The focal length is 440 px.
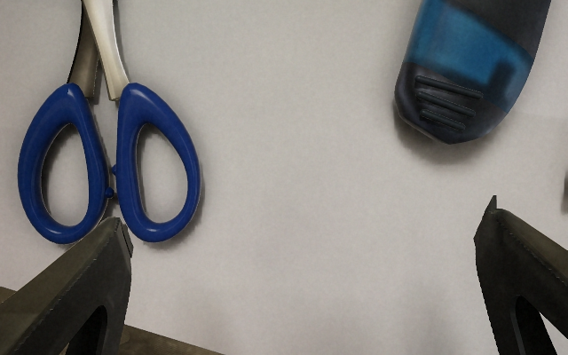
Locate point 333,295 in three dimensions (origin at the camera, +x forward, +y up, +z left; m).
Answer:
(0.179, -0.047, -0.020)

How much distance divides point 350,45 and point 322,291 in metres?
0.10

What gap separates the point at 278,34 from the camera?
0.533 feet

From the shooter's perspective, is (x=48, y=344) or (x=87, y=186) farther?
(x=87, y=186)

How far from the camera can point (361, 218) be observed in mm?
174

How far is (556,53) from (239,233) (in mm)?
136

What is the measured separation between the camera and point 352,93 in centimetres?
16.6

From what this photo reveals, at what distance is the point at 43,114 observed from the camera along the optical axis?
0.521 ft

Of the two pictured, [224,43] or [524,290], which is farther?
[224,43]

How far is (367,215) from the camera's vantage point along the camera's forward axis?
0.570 feet

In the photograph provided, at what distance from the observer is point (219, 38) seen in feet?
0.53

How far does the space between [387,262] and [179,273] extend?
0.272ft

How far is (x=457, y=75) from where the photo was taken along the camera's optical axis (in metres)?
0.14

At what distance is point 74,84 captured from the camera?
0.16 metres

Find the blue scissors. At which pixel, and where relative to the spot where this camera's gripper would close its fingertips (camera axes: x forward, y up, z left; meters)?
(46, 126), offset (0.055, 0.031, 0.090)

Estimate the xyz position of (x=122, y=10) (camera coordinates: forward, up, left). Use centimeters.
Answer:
(16.1, 6.1, 5.8)

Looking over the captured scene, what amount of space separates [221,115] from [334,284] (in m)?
0.08
